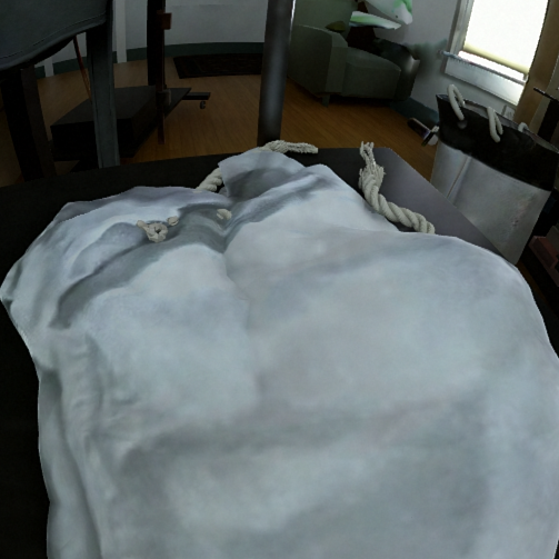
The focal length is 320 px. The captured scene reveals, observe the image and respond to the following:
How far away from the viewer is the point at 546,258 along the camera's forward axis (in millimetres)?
790

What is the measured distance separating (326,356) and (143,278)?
0.311 feet

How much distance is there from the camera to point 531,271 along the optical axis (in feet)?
2.736

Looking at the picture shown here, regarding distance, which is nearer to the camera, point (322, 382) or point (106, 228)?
point (322, 382)

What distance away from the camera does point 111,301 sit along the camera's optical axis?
0.394 ft

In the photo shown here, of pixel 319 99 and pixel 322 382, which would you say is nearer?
pixel 322 382

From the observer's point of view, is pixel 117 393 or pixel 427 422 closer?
pixel 427 422

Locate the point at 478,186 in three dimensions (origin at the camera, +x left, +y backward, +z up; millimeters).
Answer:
(-552, -735, 245)

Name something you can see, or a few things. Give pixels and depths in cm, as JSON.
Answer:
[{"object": "thick twisted rope", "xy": [373, 175], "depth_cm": 24.8}]

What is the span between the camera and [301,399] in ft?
0.238

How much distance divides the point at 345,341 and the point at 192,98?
1.831 m

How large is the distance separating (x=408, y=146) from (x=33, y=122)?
5.349 feet

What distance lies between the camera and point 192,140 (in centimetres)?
129.8

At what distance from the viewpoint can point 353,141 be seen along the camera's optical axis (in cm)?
142.5

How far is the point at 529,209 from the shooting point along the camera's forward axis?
0.699 m

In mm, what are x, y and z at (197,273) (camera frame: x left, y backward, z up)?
(34, -129, 2)

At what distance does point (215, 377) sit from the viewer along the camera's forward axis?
8.7 cm

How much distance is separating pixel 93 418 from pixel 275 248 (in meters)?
0.101
